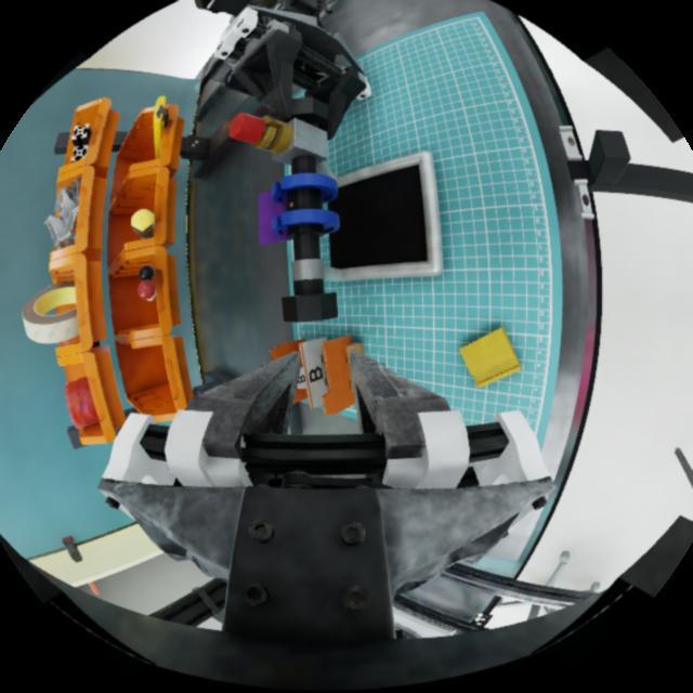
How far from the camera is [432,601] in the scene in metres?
0.29

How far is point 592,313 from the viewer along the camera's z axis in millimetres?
144

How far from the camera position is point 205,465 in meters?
0.07

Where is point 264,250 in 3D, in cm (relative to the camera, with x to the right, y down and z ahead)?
(-11.8, -13.9, 36.8)

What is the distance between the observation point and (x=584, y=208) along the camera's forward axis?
0.418 ft

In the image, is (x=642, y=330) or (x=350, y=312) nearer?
(x=350, y=312)

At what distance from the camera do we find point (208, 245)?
49.4 cm

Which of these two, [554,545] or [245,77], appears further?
[554,545]

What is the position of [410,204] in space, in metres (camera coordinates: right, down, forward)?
(0.055, -0.121, 0.208)

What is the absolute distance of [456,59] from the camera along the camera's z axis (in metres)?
0.14

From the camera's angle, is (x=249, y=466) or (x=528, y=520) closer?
(x=249, y=466)

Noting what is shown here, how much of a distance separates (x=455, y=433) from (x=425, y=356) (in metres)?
0.17

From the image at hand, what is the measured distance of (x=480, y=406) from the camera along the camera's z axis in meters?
0.21

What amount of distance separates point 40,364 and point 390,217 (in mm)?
690

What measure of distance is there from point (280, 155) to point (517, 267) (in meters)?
0.19

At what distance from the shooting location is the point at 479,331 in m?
0.20

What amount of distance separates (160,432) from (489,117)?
0.974 feet
